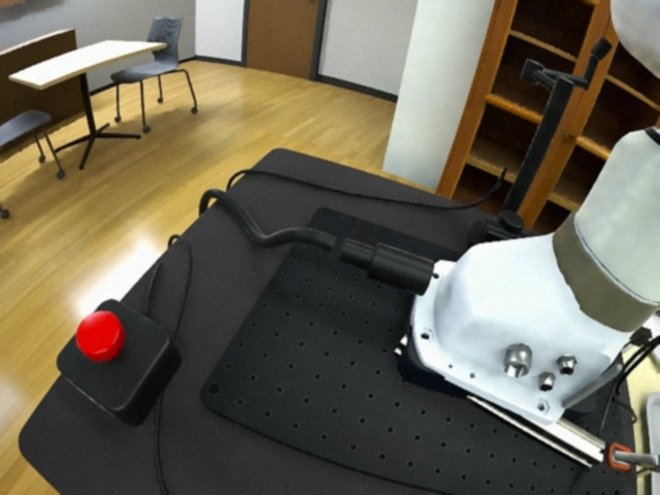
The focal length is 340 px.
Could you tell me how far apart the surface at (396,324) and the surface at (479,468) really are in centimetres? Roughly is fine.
17 centimetres

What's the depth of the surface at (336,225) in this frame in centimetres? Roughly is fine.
44 centimetres

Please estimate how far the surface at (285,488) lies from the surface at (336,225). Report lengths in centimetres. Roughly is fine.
31 centimetres

